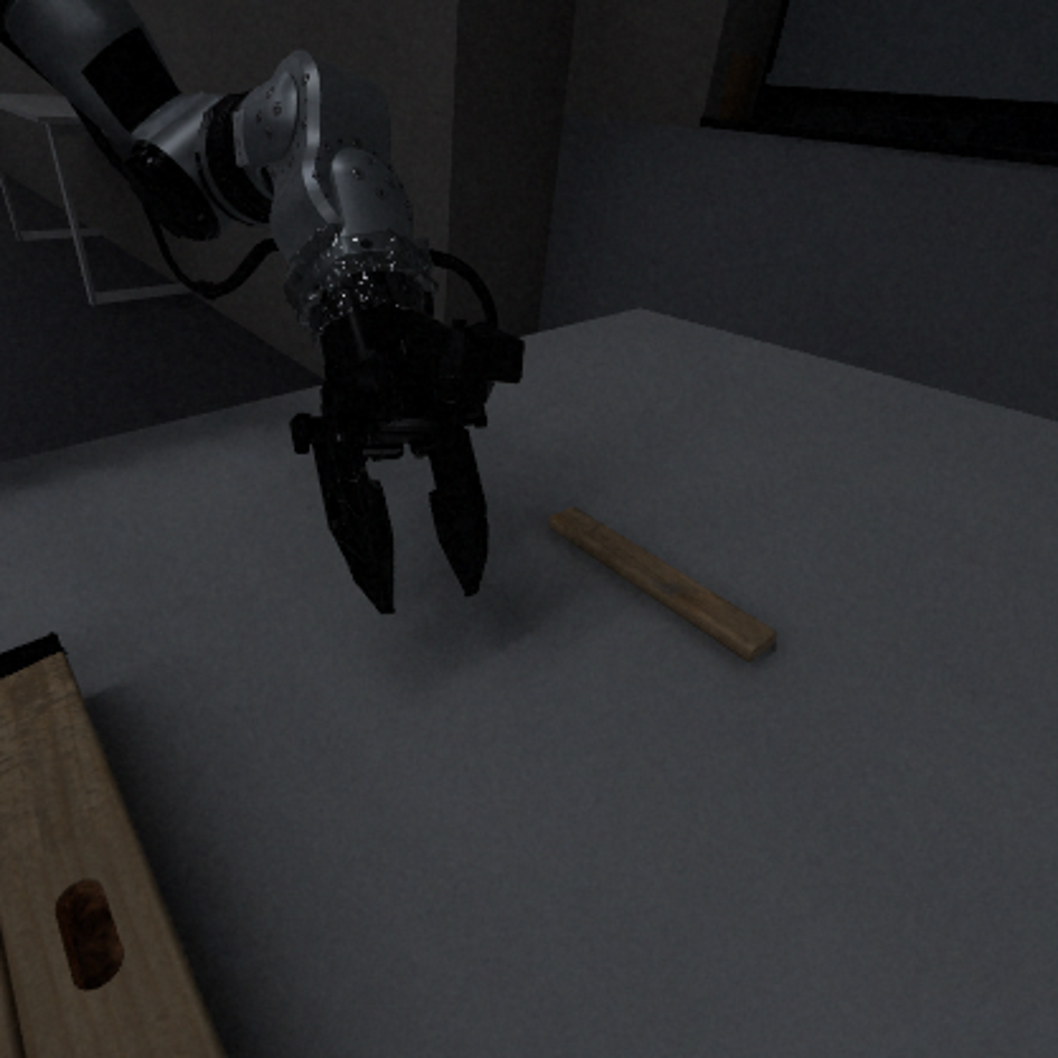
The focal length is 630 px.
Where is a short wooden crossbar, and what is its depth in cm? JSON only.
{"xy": [709, 607], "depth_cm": 32.7}
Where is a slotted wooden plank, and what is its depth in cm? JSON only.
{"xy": [130, 1000], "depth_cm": 15.0}
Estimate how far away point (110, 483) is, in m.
0.423
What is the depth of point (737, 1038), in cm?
18.2
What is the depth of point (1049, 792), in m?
0.256
